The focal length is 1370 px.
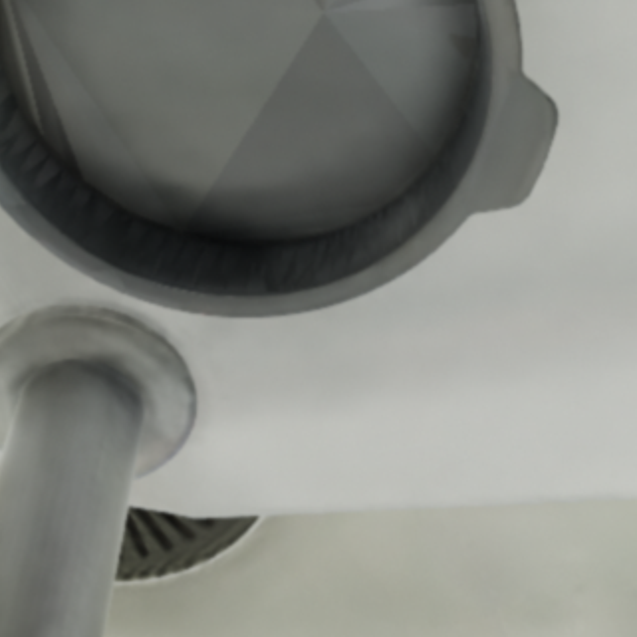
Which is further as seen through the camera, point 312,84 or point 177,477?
point 177,477

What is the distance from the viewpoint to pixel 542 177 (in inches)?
9.85

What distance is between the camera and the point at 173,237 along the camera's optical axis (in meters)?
0.175

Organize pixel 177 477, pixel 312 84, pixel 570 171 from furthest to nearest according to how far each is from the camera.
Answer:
pixel 177 477 > pixel 570 171 > pixel 312 84

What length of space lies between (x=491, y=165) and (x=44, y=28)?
5.5cm

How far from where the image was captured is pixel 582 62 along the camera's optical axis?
23.7 cm

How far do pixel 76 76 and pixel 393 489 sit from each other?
6.00 inches

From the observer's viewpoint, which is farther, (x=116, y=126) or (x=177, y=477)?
(x=177, y=477)

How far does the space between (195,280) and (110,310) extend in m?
0.102

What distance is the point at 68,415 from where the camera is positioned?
25.8cm

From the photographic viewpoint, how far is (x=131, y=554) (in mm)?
927

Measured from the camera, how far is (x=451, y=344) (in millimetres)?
272

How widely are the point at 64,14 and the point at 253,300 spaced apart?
41 millimetres

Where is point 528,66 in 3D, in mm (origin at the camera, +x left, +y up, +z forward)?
(-37, 44, 238)

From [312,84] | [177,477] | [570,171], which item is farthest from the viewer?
[177,477]

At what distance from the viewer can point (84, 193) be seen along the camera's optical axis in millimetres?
172

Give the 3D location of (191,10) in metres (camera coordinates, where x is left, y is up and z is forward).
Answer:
(0.015, 0.036, 0.158)

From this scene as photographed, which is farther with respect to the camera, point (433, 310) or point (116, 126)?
point (433, 310)

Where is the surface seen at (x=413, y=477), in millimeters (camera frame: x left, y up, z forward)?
(-20, -34, 292)

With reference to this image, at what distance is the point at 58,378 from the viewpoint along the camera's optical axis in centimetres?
26.8

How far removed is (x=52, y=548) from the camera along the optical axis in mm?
231
